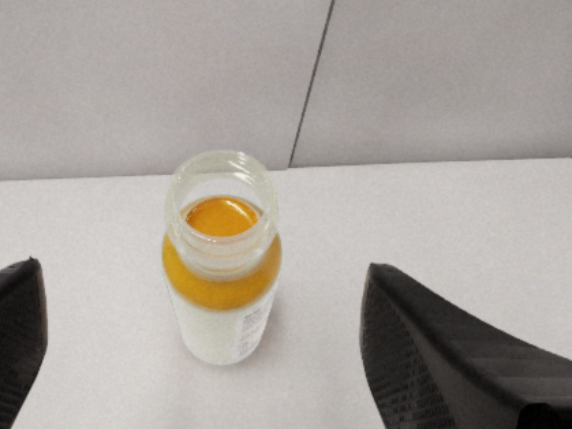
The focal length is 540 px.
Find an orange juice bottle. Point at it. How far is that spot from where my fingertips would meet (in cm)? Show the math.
Where the fingertips would meet: at (203, 296), depth ≈ 12.7 cm
Orange juice bottle: at (228, 295), depth ≈ 21.2 cm
Ahead = object depth - fingertip depth = 21.2 - 12.7 = 8.5 cm
Right of the fingertips ≈ 0.7 cm
Down from the fingertips ≈ 1.7 cm
Total distance = √(ahead² + right² + down²) = √(8.5² + 0.7² + 1.7²) = 8.7 cm
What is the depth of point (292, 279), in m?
0.358
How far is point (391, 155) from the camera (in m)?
0.387
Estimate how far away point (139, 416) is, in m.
0.320
